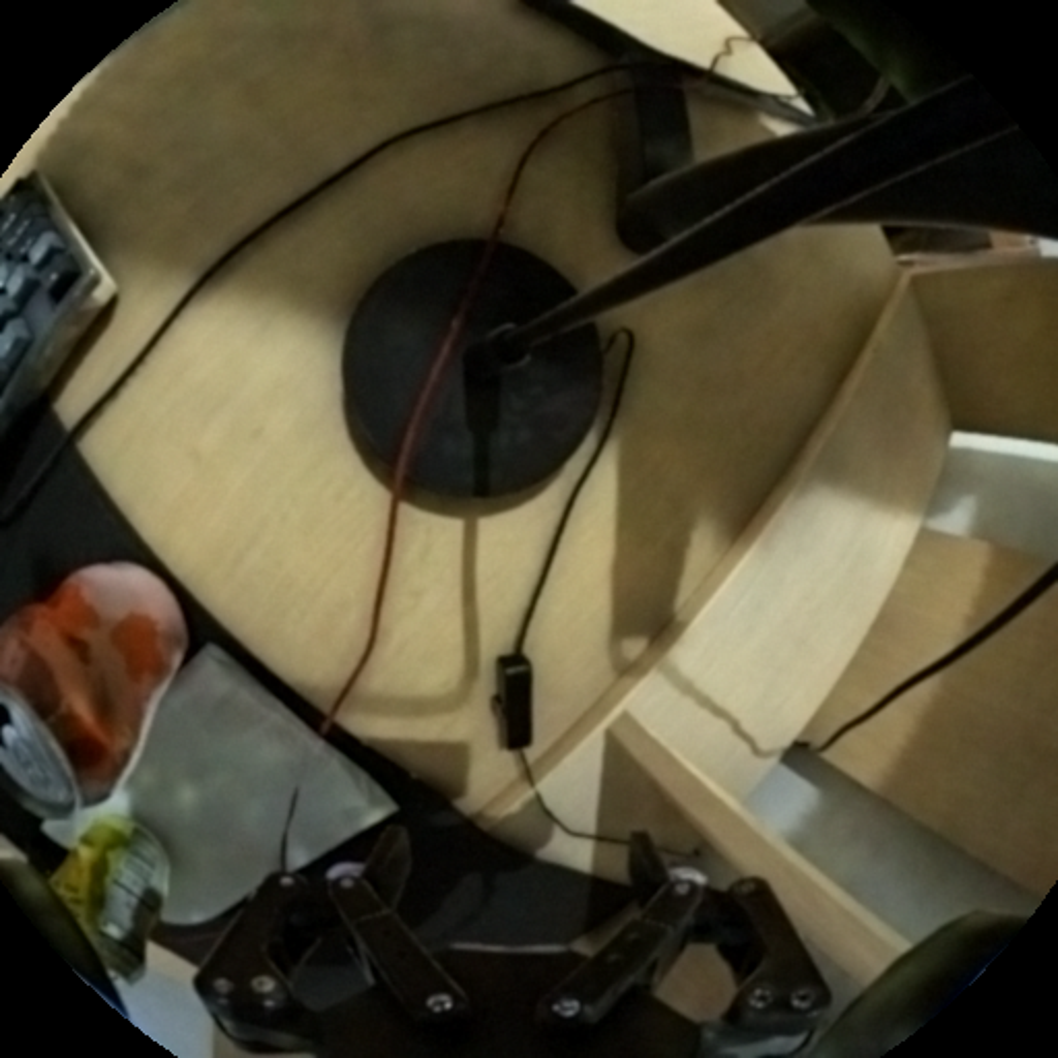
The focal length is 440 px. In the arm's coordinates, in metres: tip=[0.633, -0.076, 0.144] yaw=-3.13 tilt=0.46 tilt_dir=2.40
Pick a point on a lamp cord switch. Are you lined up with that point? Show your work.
Lamp cord switch: pixel (513, 687)
Spot straight below the gripper: (466, 716)
Offset right in the picture: about 0.022 m
Offset up in the picture: about 0.029 m
Picture right, in the arm's axes = (cos(yaw), sin(yaw)) = (cos(-3.13), sin(-3.13)) = (-1.000, -0.012)
Picture up, in the arm's axes = (-sin(yaw), cos(yaw)) = (0.012, -1.000)
Move = offset right * picture right + offset up * picture up = 0.022 * (-1.000, -0.012) + 0.029 * (0.012, -1.000) = (-0.022, -0.029) m
Target = tip + move = (0.633, -0.076) + (-0.022, -0.029) = (0.611, -0.105) m
Distance to move = sqrt((-0.022)^2 + (-0.029)^2) = 0.036 m
Lined up (within 0.02 m)? 0.036 >= 0.02, so no
